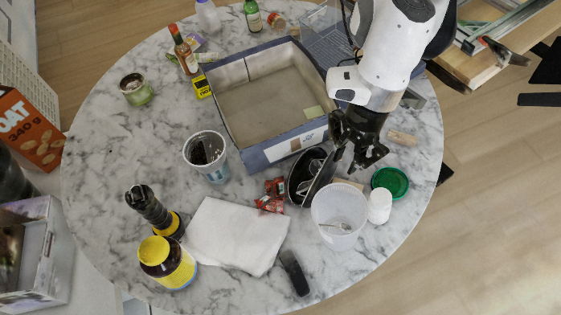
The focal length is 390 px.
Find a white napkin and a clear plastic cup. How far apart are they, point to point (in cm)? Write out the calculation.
White napkin: pixel (210, 239), depth ≈ 90.8 cm
Clear plastic cup: pixel (355, 211), depth ≈ 87.1 cm
Difference in the image plane ≈ 34.0 cm
Depth difference = 90.8 − 87.1 = 3.7 cm
Distance = √(difference in the image plane² + depth difference²) = √(34.0² + 3.7²) = 34.2 cm
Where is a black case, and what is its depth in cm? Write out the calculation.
Position in the image: (299, 172)
Opposite edges: (294, 204), (324, 149)
Span in pixels = √((324 − 294)² + (204 − 149)²) = 63 px
Real span ≈ 16.1 cm
Depth = focal length × real span / span in pixels = 390 × 16.1 / 63 = 99.7 cm
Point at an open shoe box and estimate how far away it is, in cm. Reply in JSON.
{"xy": [259, 88], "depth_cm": 115.9}
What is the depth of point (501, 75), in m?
2.099
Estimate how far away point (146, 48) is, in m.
1.296
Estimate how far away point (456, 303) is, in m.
1.490
